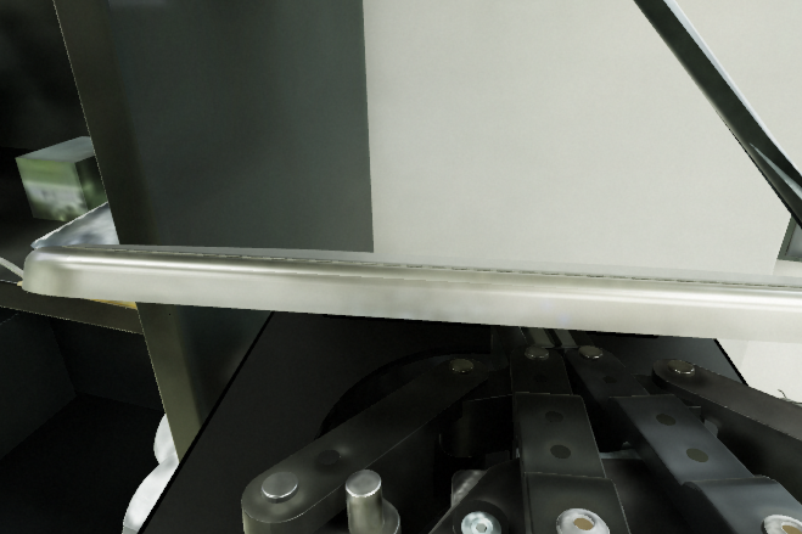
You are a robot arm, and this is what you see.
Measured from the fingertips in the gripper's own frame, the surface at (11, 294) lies 34 centimeters left, 8 centimeters down and 19 centimeters forward.
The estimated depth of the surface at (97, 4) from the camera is 22 centimeters.
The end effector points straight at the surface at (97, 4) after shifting 17 centimeters left and 11 centimeters up.
